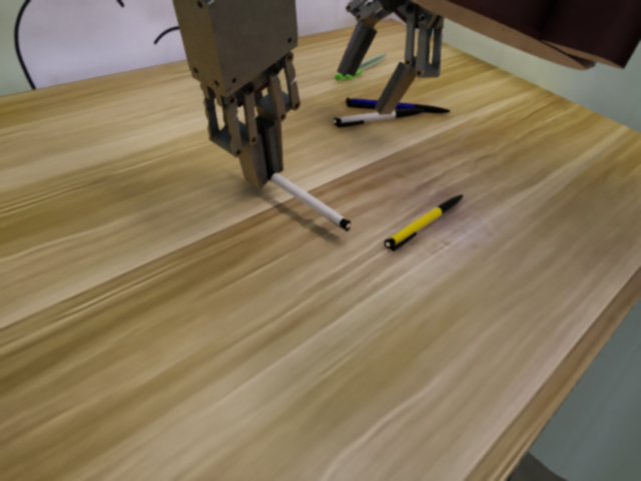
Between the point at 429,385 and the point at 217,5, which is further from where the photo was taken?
the point at 429,385

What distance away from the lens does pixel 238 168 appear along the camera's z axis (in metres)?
0.66

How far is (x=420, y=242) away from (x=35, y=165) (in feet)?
1.17

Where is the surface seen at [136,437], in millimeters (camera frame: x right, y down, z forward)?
(-108, 116, 389)

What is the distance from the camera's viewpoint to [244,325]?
48.3 cm

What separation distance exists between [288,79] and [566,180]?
399 millimetres

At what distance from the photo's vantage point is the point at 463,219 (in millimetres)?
665

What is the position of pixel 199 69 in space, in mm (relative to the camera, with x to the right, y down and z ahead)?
(-91, -128, 496)

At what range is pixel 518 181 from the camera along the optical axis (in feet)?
2.48

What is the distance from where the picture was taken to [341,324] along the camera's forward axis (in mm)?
504

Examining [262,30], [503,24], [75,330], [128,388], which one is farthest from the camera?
[262,30]

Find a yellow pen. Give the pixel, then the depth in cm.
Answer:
[409,235], 61.5 cm

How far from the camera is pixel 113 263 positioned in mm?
509

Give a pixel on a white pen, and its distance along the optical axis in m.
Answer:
(290,185), 0.605 m

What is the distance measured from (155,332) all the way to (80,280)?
7.6 cm

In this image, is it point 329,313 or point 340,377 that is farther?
point 329,313

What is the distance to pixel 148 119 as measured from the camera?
27.69 inches

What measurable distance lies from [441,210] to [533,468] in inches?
36.75

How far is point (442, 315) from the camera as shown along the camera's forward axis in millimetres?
537
